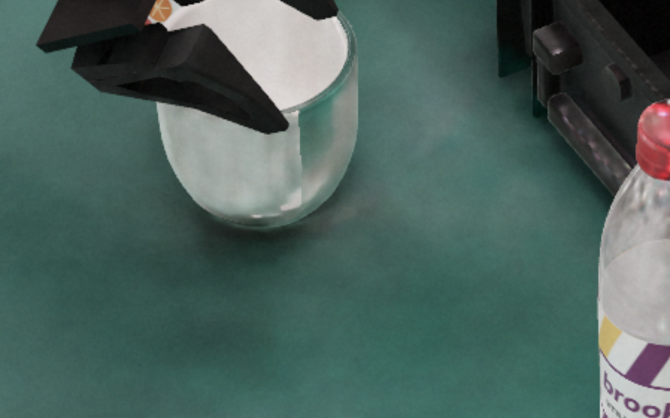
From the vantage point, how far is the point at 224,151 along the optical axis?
202.0 centimetres

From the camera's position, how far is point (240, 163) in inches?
79.66

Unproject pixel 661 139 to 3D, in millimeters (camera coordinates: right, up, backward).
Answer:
(131, 28, -1778)

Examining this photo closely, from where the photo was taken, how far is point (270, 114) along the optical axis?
182.1cm

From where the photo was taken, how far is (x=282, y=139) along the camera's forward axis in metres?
2.015

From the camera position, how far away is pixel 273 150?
6.620 feet

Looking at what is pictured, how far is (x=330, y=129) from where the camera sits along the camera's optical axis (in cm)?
202.8

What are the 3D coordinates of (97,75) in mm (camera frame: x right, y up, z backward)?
(-97, 54, -1808)

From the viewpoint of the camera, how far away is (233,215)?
6.748 feet

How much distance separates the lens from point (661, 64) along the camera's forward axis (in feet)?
6.976

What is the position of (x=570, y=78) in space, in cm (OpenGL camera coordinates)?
(11.1, 6.2, -209.7)

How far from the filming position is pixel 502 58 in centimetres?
213.4
